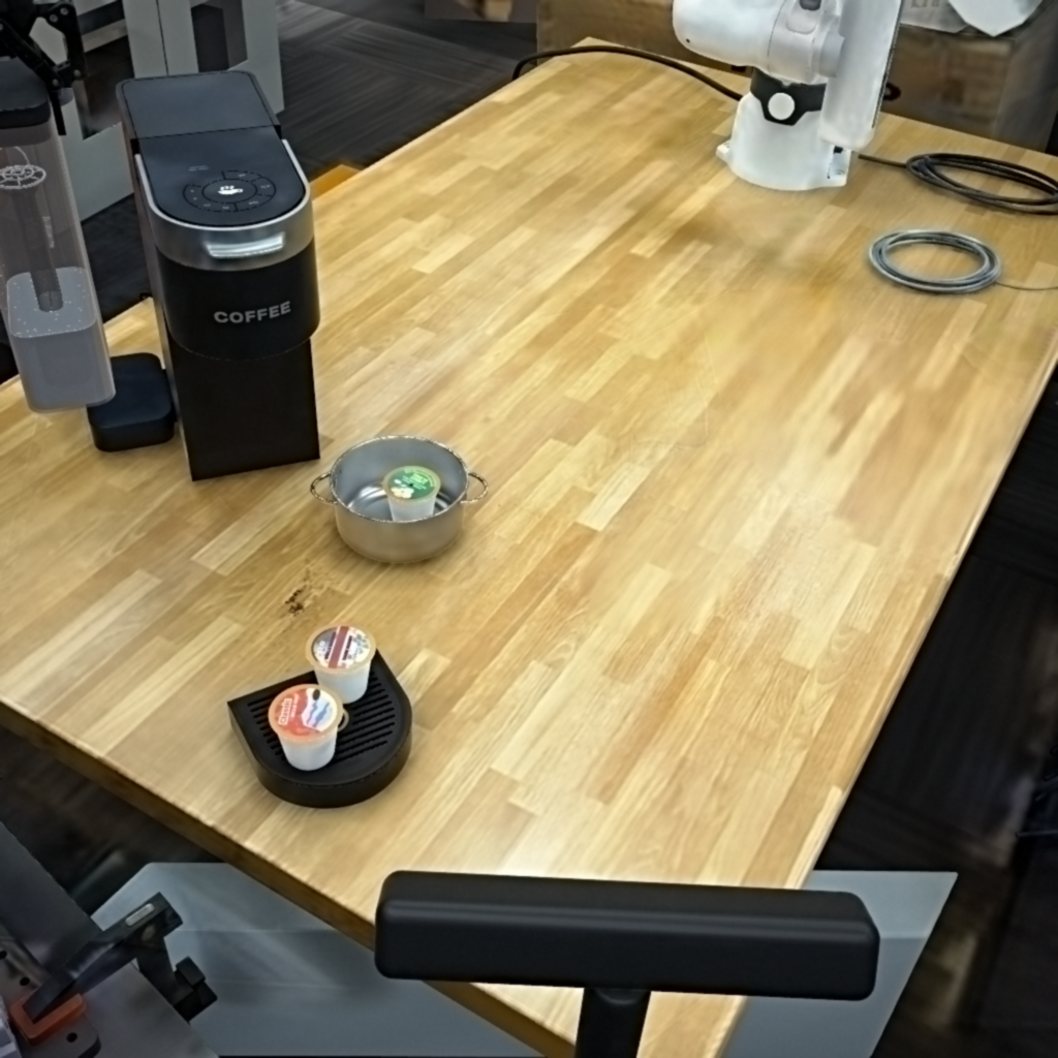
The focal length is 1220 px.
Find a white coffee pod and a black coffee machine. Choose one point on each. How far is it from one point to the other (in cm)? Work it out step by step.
White coffee pod: at (289, 716), depth ≈ 83.6 cm
Black coffee machine: at (225, 367), depth ≈ 106.4 cm
Difference in the image plane ≈ 28.8 cm
Depth difference = 106.4 − 83.6 = 22.8 cm
Total distance = √(difference in the image plane² + depth difference²) = √(28.8² + 22.8²) = 36.7 cm
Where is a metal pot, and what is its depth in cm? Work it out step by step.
Pixel: (353, 494)
Edge pixels: (351, 447), (449, 545)
Size in the image = √((449 − 351)² + (545 − 447)²) = 139 px
True size ≈ 12.8 cm
Depth = focal length × true size / size in the image = 1220 × 12.8 / 139 = 112.3 cm
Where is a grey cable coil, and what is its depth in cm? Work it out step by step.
Pixel: (971, 242)
Edge pixels: (871, 262), (1001, 262)
Size in the image = 1001 − 871 = 130 px
True size ≈ 16.7 cm
Depth = focal length × true size / size in the image = 1220 × 16.7 / 130 = 156.7 cm
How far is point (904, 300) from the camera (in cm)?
145.0
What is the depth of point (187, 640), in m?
0.984
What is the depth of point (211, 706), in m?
0.934
